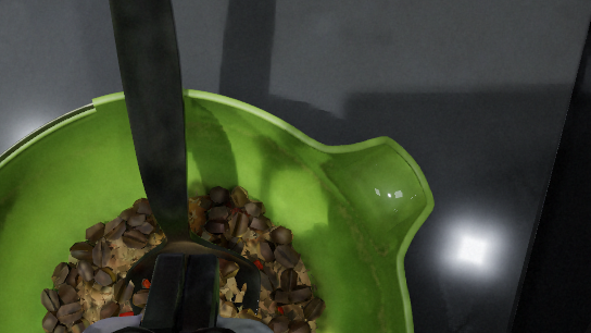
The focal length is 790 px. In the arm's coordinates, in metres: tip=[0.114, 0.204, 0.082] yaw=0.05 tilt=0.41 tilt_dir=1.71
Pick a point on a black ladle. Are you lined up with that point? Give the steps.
Black ladle: at (153, 9)
Going straight down, the gripper lands at: (228, 260)
Offset right in the picture ≈ -0.020 m
Offset up in the picture ≈ 0.089 m
Picture right, in the arm's axes = (cos(yaw), sin(yaw)) = (cos(0.05), sin(0.05)) = (0.999, 0.050)
Picture up, in the arm's axes = (-sin(yaw), cos(yaw)) = (-0.050, 0.999)
Move = offset right · picture right + offset up · picture up = -0.020 · (0.999, 0.050) + 0.089 · (-0.050, 0.999) = (-0.024, 0.088) m
Target = tip + move = (0.114, 0.204) + (-0.024, 0.088) = (0.090, 0.292) m
Length of the move = √((-0.024)² + 0.088²) = 0.091 m
Lined up (within 0.02 m)? 0.091 ≥ 0.02, so no
